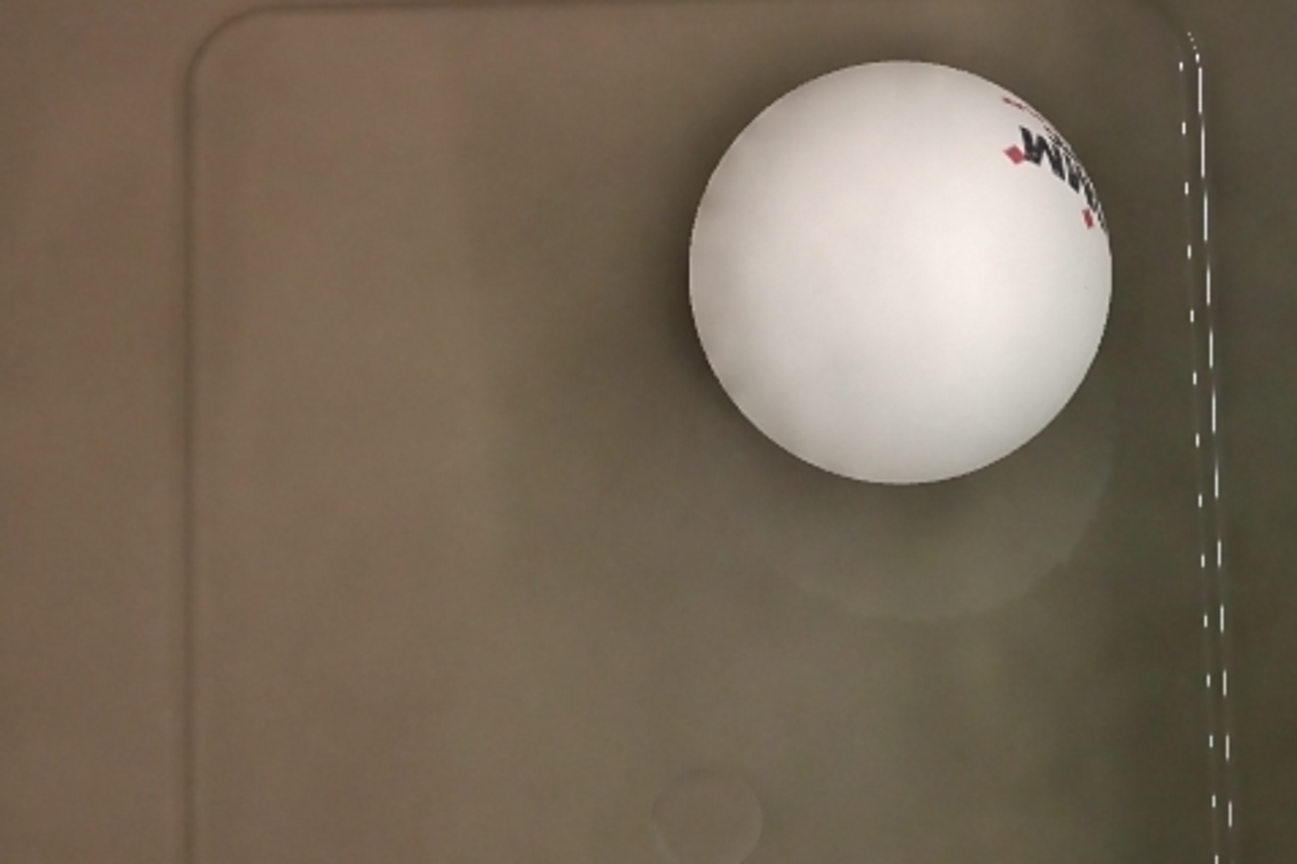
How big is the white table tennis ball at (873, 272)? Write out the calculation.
Physical span ≈ 4.0 cm
Opposite edges: (690, 272), (1111, 272)
Apparent span = 1111 − 690 = 421 px
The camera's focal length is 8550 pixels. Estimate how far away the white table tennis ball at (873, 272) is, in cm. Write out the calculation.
Distance = focal length × physical span ÷ apparent span = 8550 × 4.0 ÷ 421 = 81.2 cm
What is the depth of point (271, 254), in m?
0.835
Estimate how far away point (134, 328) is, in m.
0.833
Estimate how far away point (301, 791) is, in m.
0.817
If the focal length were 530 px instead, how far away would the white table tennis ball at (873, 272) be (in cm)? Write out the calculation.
Distance = focal length × physical span ÷ apparent span = 530 × 4.0 ÷ 421 = 5.0 cm
